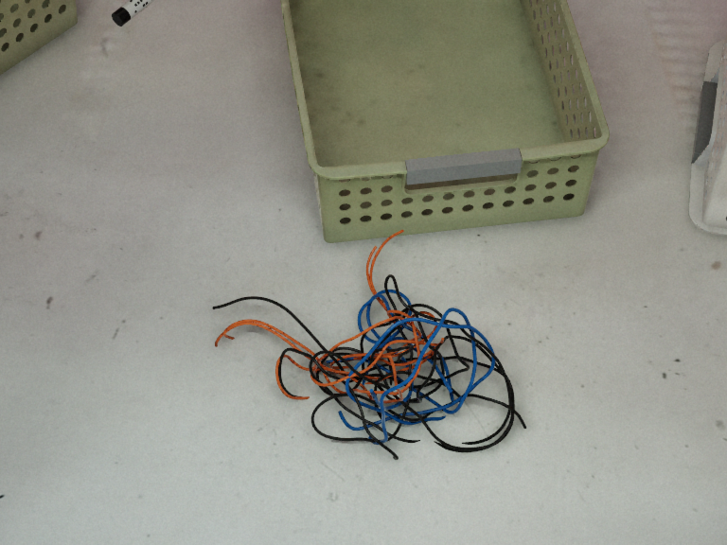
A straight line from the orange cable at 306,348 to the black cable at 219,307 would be 65 mm long.
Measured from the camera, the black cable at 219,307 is 1060 mm away.
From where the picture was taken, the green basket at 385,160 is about 1184 mm away.
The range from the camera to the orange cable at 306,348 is 1052 mm.
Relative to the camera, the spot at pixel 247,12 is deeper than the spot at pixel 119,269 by 172 mm.
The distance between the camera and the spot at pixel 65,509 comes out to 996 mm.
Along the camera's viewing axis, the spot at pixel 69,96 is 1232 mm out.
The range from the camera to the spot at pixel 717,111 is 1167 mm.
